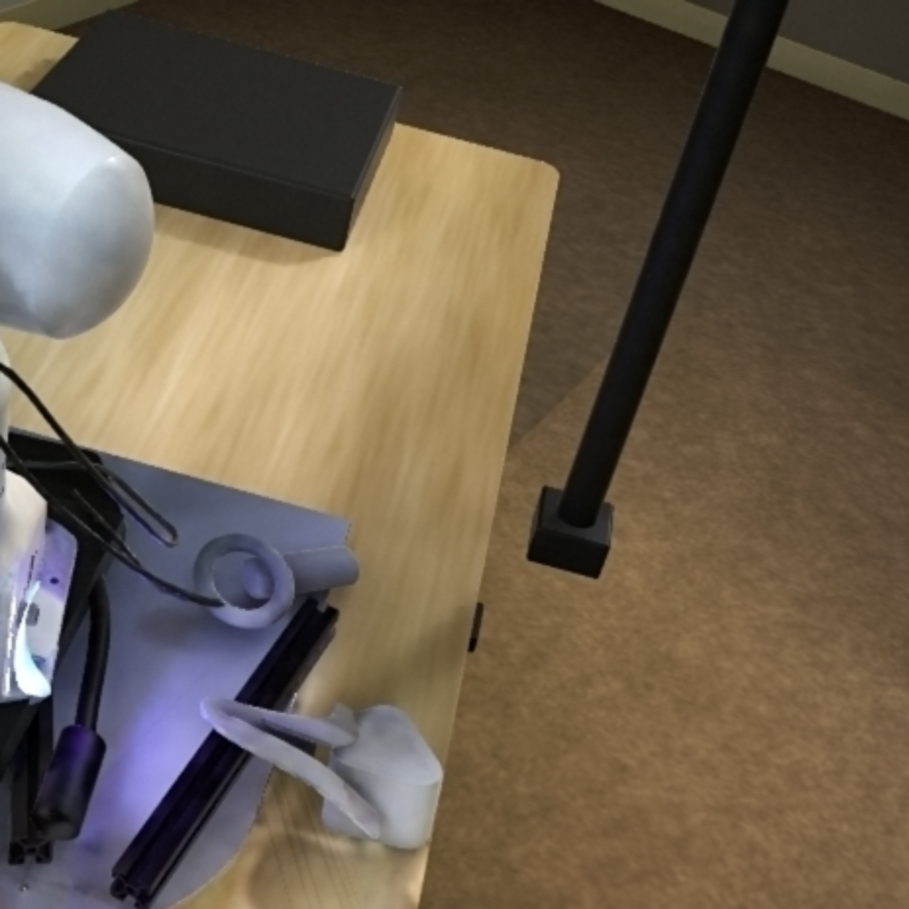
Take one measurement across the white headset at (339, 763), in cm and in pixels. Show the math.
True size ≈ 13.3 cm
Opposite edges: (226, 737), (439, 787)
Size in pixels = √((439 − 226)² + (787 − 737)²) = 219 px
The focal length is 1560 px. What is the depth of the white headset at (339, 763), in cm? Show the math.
Distance from the camera = focal length × true size / size in pixels = 1560 × 13.3 / 219 = 94.7 cm
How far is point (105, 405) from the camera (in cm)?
129.5
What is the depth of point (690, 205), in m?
1.06
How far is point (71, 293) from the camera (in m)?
0.71
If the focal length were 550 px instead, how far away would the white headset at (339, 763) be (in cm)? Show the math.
Distance from the camera = focal length × true size / size in pixels = 550 × 13.3 / 219 = 33.4 cm
